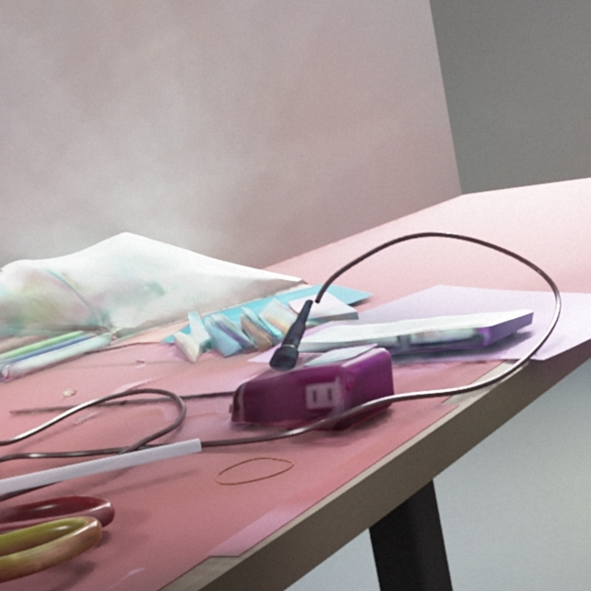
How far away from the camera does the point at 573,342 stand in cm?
85.0

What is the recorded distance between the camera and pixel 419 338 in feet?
3.00

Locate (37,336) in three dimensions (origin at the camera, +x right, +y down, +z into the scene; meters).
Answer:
(-0.249, 0.040, 1.251)

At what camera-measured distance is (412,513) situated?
2.894ft

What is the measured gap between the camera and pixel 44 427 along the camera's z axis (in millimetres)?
905

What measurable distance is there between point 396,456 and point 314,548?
0.299ft

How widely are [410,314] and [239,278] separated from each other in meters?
0.31

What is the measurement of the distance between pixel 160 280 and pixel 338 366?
1.886 ft

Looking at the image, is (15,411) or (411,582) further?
(15,411)

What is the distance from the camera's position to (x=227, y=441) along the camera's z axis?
0.78 metres

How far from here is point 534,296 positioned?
42.62 inches

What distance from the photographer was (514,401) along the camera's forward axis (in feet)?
2.72

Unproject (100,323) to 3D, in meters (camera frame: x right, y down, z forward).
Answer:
(-0.193, 0.027, 1.286)

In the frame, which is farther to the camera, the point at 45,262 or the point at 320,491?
the point at 45,262

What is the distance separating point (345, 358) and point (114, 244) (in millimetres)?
601

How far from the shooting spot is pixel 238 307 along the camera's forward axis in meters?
1.25

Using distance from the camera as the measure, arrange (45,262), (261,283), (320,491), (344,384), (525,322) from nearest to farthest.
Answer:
(320,491) < (344,384) < (525,322) < (45,262) < (261,283)

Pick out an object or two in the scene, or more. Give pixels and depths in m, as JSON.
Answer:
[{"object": "power cord", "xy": [507, 372], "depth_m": 0.817}, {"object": "folded paper", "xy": [229, 345], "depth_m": 1.092}, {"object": "purple block", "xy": [345, 371], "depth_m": 0.758}]
